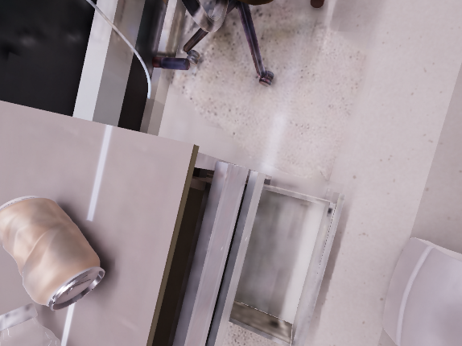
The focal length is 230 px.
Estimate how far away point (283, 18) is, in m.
1.08
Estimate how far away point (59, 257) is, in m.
0.23
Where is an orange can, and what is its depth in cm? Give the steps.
Position in the image: (48, 236)
Edges: (12, 199), (79, 299)
Span in pixels = √((79 − 12)² + (299 − 199)²) = 120 px
Actual span ≈ 13.0 cm
Depth = focal length × actual span / span in pixels = 230 × 13.0 / 120 = 24.9 cm
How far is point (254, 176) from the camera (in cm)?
57.9
